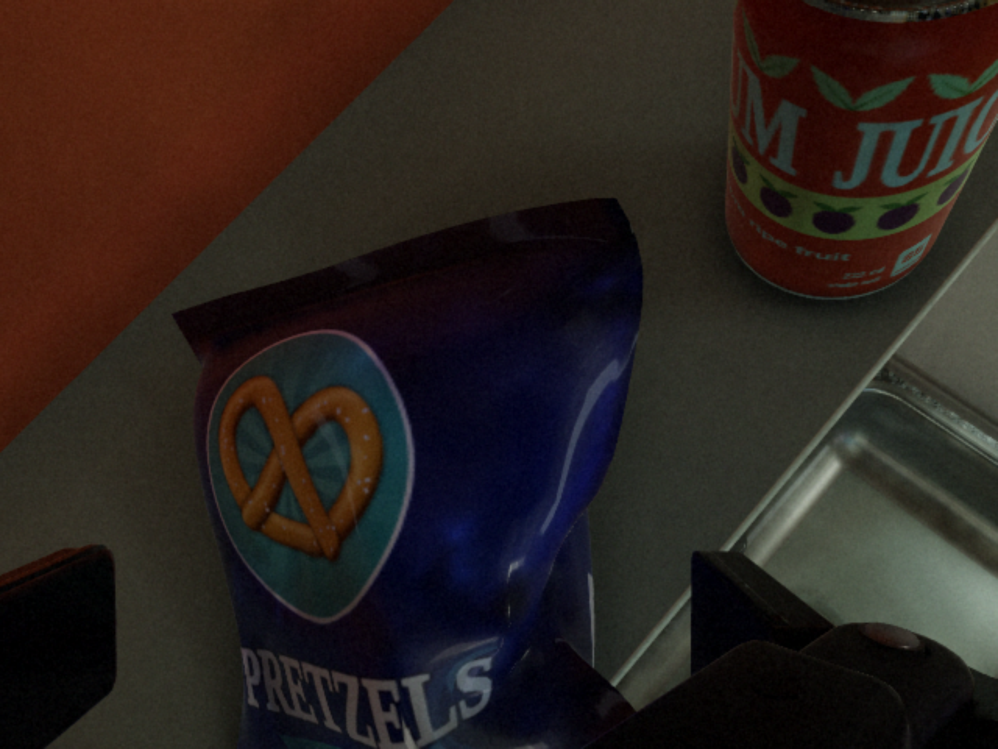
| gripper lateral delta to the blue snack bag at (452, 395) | Right 5 mm. |
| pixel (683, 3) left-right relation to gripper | Right. |
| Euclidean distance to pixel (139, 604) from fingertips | 144 mm. |
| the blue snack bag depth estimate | 153 mm. |
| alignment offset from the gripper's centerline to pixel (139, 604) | Left 93 mm; down 34 mm. |
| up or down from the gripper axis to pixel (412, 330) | Up. |
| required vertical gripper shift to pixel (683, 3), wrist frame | Up 160 mm. |
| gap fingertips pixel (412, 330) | 53 mm. |
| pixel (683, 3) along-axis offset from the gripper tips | 140 mm. |
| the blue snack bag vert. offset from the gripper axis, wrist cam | Up 32 mm. |
